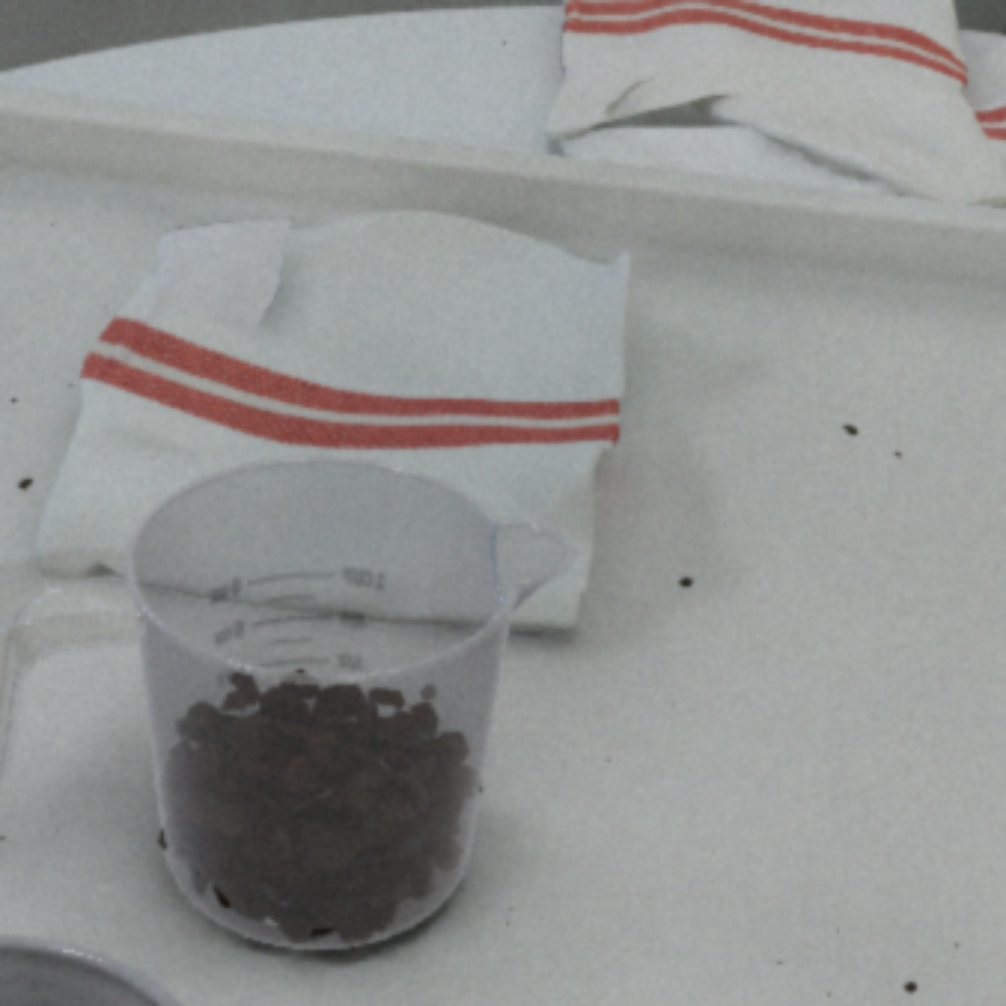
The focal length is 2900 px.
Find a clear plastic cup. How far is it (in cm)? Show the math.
Location: (424, 578)
Edges: (181, 886), (305, 455)
Apparent span = √((305 - 181)² + (886 - 455)²) = 448 px
Physical span ≈ 9.9 cm
Depth = focal length · physical span / apparent span = 2900 · 9.9 / 448 = 64.1 cm
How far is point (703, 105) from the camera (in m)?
0.992
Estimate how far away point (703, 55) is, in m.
1.000
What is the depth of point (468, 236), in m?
0.866
